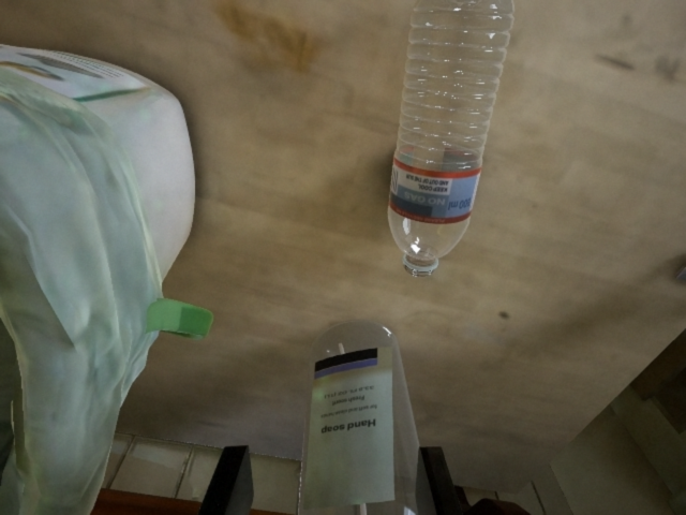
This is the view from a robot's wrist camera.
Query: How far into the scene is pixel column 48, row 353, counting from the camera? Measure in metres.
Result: about 0.104 m
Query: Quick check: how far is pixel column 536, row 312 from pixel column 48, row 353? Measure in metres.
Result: about 0.391 m
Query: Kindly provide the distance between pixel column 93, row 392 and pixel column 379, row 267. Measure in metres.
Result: about 0.256 m
